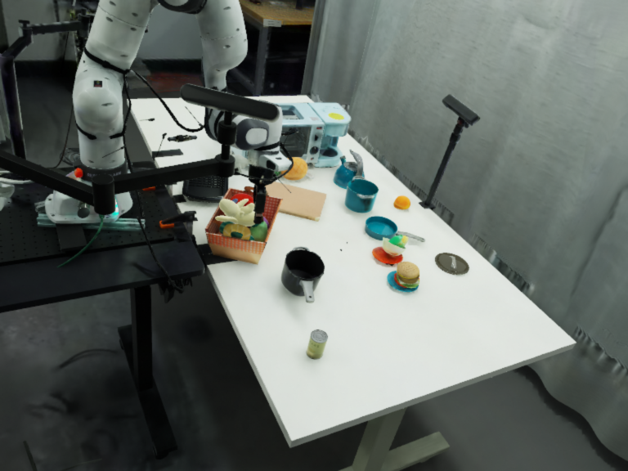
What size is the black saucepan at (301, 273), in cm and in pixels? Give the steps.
True span ≈ 13.7 cm
Edges: (294, 295), (309, 250)
Apparent span = √((309 - 294)² + (295 - 250)²) = 47 px
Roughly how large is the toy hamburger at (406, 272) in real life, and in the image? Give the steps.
True span ≈ 7.8 cm
Edges: (406, 261), (406, 287)
Apparent span = 287 - 261 = 26 px
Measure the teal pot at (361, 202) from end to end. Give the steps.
True span ≈ 10.8 cm
Edges: (346, 190), (375, 199)
Apparent span = √((375 - 346)² + (199 - 190)²) = 30 px
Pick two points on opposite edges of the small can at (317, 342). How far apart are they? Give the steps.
True span ≈ 7.4 cm
Edges: (312, 358), (321, 330)
Apparent span = √((321 - 312)² + (358 - 330)²) = 29 px
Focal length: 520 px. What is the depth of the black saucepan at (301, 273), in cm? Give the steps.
Depth = focal length · true span / apparent span = 520 · 13.7 / 47 = 151.6 cm
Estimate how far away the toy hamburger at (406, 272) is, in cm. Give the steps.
Depth = focal length · true span / apparent span = 520 · 7.8 / 26 = 156.0 cm
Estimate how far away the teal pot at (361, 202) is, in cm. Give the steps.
Depth = focal length · true span / apparent span = 520 · 10.8 / 30 = 187.2 cm
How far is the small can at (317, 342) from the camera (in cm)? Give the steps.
Depth = focal length · true span / apparent span = 520 · 7.4 / 29 = 132.7 cm
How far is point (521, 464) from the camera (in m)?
2.05
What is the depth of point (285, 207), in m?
1.82
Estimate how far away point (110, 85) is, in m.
1.22
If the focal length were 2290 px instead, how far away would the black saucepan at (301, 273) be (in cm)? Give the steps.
Depth = focal length · true span / apparent span = 2290 · 13.7 / 47 = 667.5 cm
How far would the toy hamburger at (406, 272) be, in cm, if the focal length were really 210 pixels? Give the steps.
Depth = focal length · true span / apparent span = 210 · 7.8 / 26 = 63.0 cm
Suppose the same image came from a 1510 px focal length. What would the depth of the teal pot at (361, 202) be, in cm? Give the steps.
Depth = focal length · true span / apparent span = 1510 · 10.8 / 30 = 543.6 cm
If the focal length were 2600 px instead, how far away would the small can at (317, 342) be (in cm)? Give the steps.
Depth = focal length · true span / apparent span = 2600 · 7.4 / 29 = 663.4 cm
